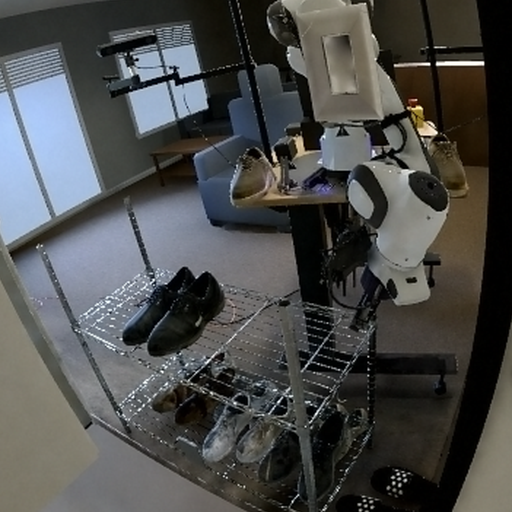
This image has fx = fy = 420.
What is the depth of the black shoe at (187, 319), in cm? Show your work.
Real size ≈ 11.0 cm
Endpoints: (172, 307), (202, 332)
Size in pixels = √((202 - 172)² + (332 - 307)²) = 39 px
Distance = focal length × real size / size in pixels = 420 × 11.0 / 39 = 118.5 cm
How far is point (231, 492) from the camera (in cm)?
129.0
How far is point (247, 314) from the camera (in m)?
2.213
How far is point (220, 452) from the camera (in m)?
1.252
